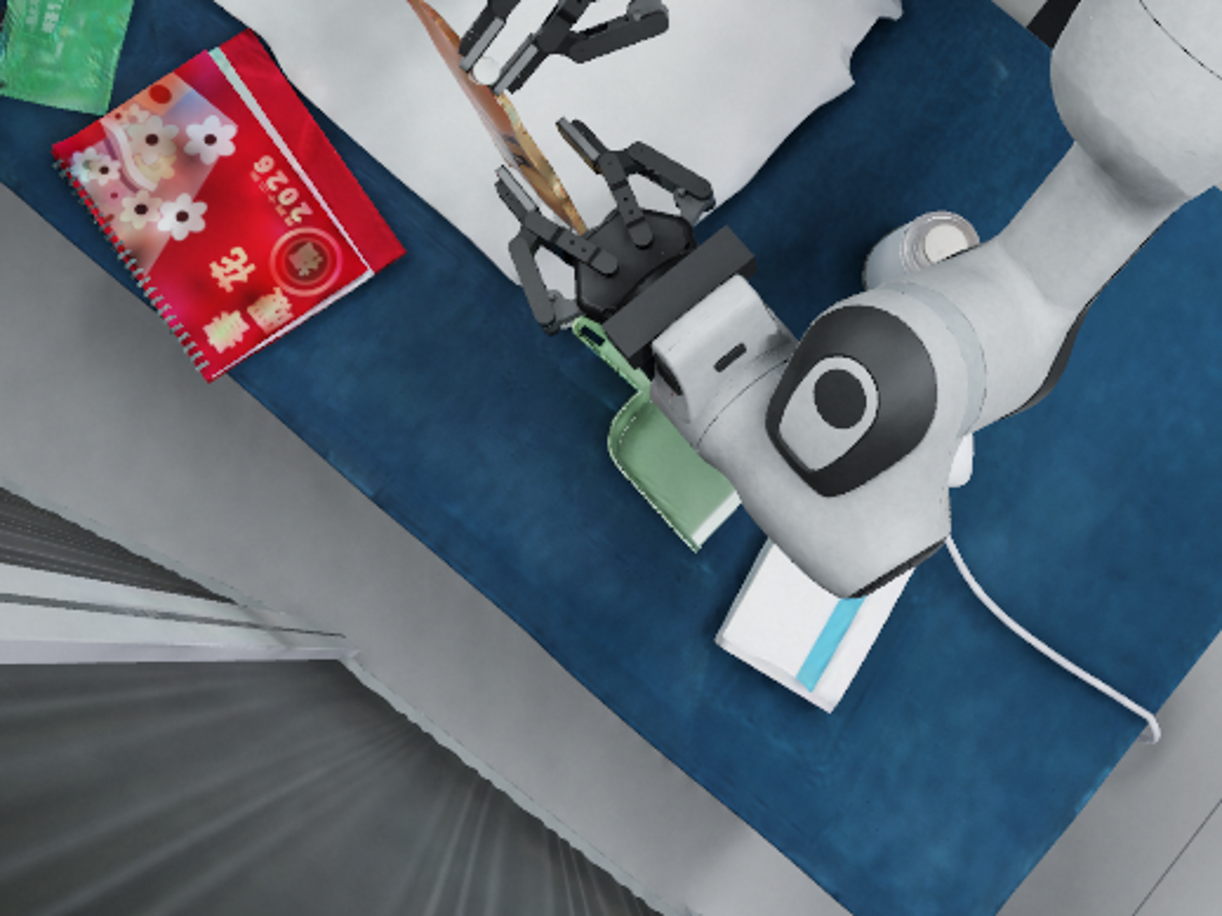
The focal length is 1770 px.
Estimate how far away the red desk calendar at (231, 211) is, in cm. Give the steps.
Actual size ≈ 21.1 cm
Edge pixels: (146, 89), (307, 319)
Size in the image = √((307 − 146)² + (319 − 89)²) = 281 px
Distance from the camera = focal length × actual size ÷ size in the image = 1770 × 21.1 ÷ 281 = 132.9 cm
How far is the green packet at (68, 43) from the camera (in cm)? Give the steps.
Actual size ≈ 8.5 cm
Edge pixels: (2, 27), (119, 56)
Size in the image = √((119 − 2)² + (56 − 27)²) = 121 px
Distance from the camera = focal length × actual size ÷ size in the image = 1770 × 8.5 ÷ 121 = 124.3 cm
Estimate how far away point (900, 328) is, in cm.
91.2
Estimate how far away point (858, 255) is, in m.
1.33
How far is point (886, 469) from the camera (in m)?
0.94
